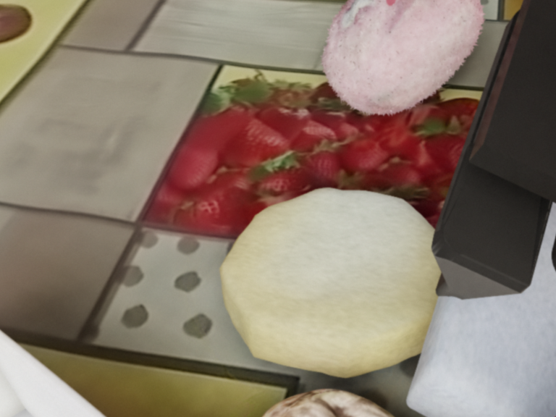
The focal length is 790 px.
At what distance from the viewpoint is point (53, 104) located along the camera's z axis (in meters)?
0.341

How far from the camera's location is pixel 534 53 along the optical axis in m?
0.135

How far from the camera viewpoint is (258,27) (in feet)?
1.240

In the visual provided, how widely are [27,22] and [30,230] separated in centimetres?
14.9

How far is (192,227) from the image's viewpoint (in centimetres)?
28.4

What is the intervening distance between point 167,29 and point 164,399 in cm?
20.7

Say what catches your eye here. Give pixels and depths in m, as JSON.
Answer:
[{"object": "pink plush pendant", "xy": [396, 56], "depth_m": 0.295}]

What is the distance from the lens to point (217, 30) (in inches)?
14.85

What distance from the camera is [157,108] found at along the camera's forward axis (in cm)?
33.6

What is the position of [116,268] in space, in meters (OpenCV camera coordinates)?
(-0.055, 0.021, 0.271)

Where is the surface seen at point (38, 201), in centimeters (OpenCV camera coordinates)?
(-8.9, -0.3, 29.8)

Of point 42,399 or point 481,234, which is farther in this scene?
point 42,399

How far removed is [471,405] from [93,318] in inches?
5.00

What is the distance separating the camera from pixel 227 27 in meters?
0.379

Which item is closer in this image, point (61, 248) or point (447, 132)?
point (61, 248)

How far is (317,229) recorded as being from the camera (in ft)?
0.821

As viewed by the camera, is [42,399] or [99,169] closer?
[42,399]

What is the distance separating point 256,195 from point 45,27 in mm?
162
